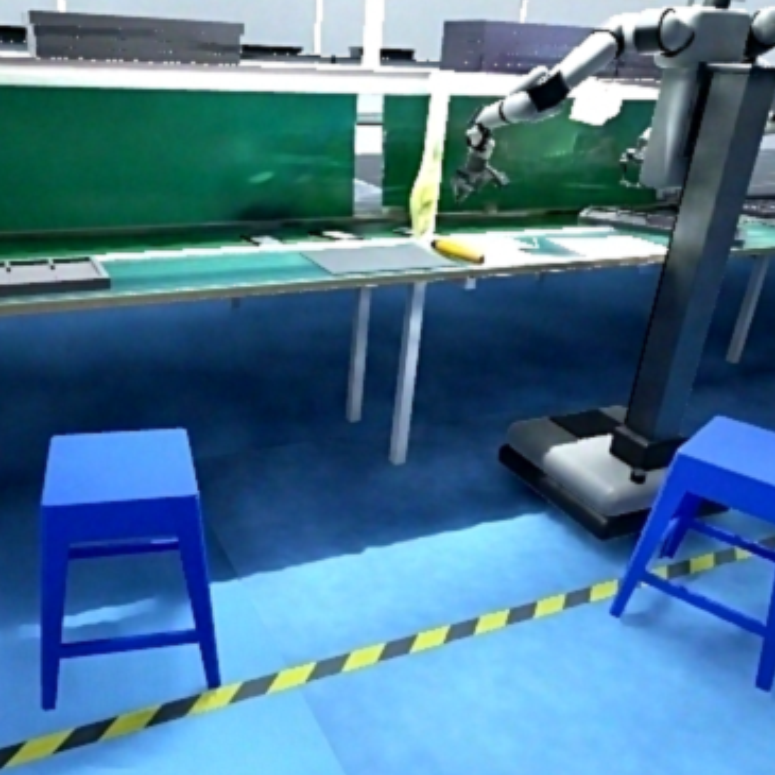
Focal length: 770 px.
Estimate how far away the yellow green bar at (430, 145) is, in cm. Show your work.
Actual span ≈ 38.8 cm
Edge pixels: (419, 239), (437, 93)
Span in the image = √((437 − 419)² + (239 − 93)²) = 147 px
Depth = focal length × actual span ÷ span in the image = 770 × 38.8 ÷ 147 = 203.2 cm
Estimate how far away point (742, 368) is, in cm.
350.5
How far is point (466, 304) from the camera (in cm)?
421.5
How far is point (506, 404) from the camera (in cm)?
302.5
